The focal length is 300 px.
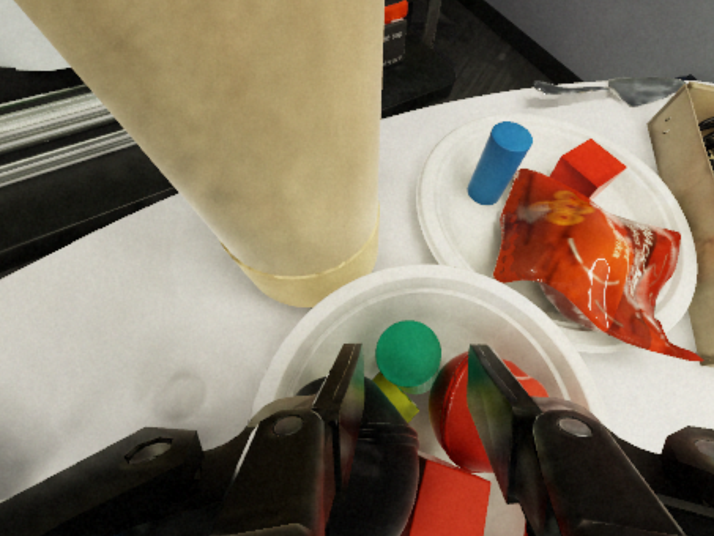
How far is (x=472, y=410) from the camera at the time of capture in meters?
0.084

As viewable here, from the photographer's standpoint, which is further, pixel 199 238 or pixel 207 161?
pixel 199 238

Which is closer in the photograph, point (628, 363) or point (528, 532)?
point (528, 532)

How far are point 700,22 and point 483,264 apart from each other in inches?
67.02

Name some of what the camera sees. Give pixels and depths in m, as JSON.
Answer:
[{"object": "red chips bag", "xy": [542, 219], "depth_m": 0.186}, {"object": "blue block", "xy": [511, 134], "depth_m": 0.193}, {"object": "green cylinder block", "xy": [407, 339], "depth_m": 0.131}]

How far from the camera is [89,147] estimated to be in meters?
0.261

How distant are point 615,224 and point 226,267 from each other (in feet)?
0.896

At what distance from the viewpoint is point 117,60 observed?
73 mm

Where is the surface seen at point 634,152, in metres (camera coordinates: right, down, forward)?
(0.283, -0.117, 0.261)

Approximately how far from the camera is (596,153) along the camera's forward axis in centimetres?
21.8

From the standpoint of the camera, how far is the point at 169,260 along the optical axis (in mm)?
230

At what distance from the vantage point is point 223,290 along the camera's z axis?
21.7 centimetres

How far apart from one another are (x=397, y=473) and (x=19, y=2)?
14.3 cm

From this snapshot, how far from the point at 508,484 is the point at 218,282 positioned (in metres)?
0.208

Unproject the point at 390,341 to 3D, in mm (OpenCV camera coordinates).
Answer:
(18, 34, 133)

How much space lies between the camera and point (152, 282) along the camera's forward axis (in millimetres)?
223

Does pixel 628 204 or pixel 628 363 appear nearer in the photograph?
pixel 628 363

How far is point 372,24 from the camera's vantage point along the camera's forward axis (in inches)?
3.28
